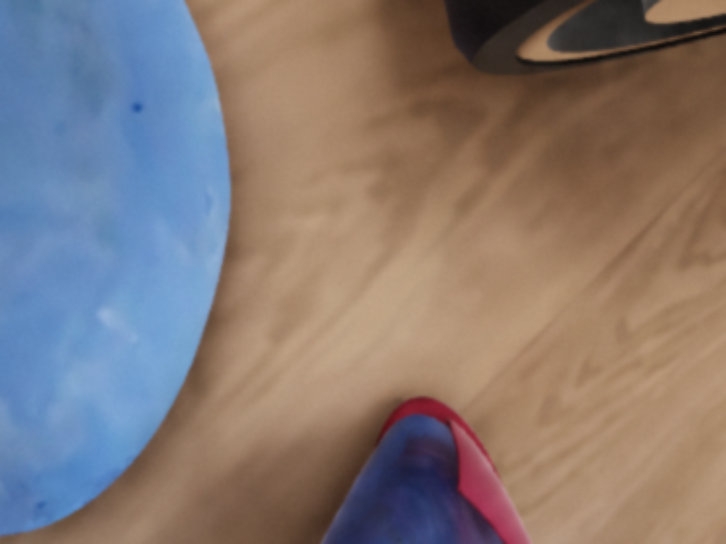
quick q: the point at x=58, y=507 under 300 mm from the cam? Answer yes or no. Yes.
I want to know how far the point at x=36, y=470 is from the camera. 153 mm.
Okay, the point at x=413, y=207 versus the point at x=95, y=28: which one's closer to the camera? The point at x=95, y=28.
